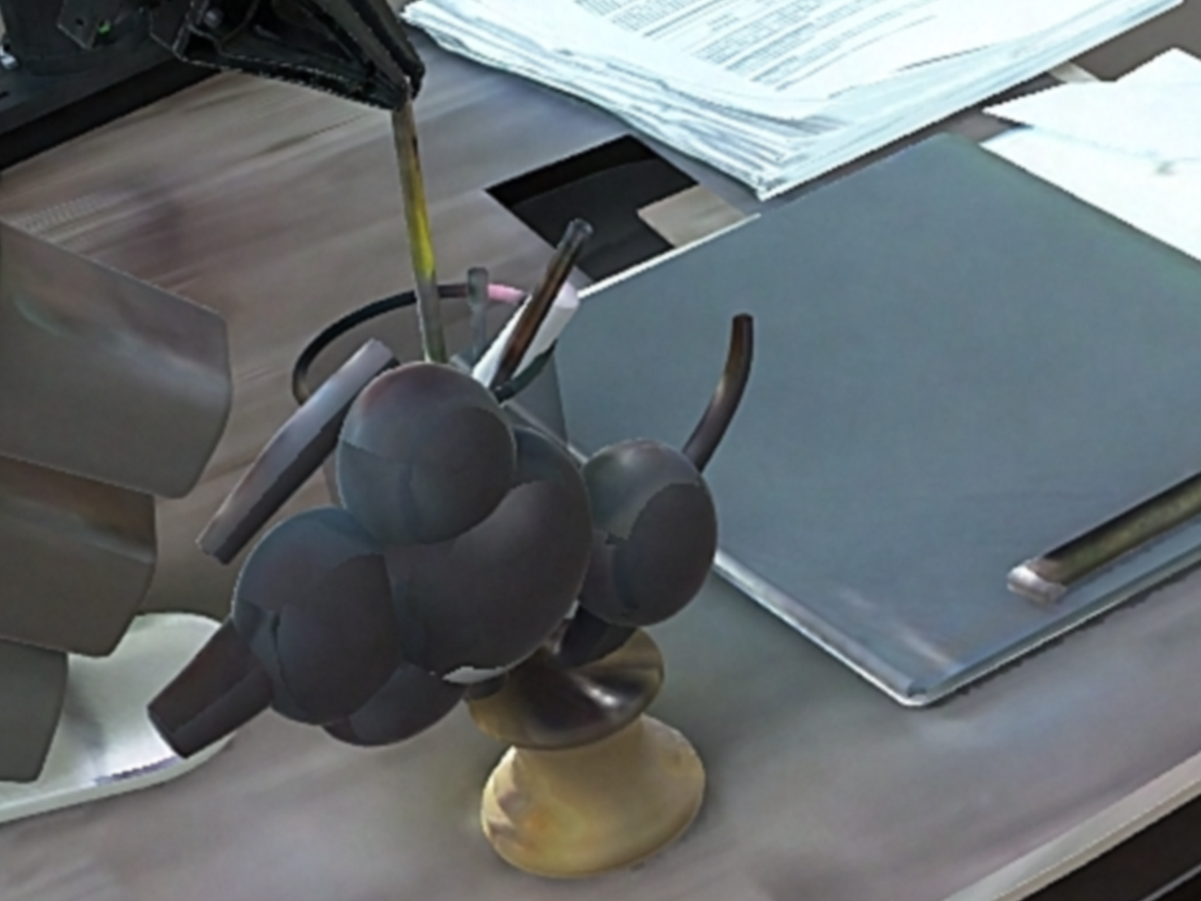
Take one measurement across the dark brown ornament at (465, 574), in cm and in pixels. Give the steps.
True span ~ 15.3 cm
Edge pixels: (198, 544), (691, 600)
Span in pixels = sqrt((691 - 198)**2 + (600 - 544)**2) = 496 px
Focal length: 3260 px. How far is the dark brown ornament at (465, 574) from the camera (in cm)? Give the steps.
Distance from the camera = focal length * true span / span in pixels = 3260 * 15.3 / 496 = 100.6 cm
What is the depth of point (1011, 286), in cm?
124.4
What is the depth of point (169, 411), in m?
1.016
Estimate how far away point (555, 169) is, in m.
1.485
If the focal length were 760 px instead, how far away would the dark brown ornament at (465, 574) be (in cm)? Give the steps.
Distance from the camera = focal length * true span / span in pixels = 760 * 15.3 / 496 = 23.4 cm
